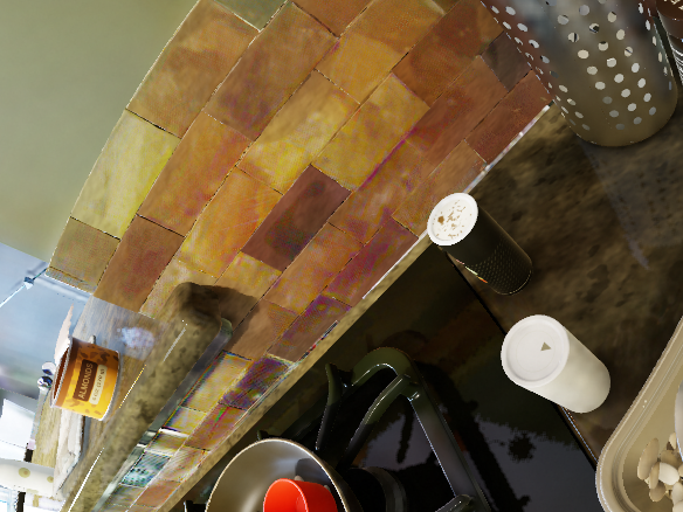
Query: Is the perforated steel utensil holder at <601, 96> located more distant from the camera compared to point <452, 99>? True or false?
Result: False.
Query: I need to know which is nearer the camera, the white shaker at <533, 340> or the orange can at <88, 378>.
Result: the white shaker
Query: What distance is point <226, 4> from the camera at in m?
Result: Point <226, 4> sits about 0.269 metres away.
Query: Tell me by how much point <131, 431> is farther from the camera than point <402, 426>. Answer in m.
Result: About 0.063 metres.
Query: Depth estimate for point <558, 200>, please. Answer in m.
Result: Close to 0.337 metres.
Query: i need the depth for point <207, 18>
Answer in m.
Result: About 0.272 metres from the camera.
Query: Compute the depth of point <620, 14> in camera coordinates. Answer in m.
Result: Roughly 0.217 metres from the viewpoint.
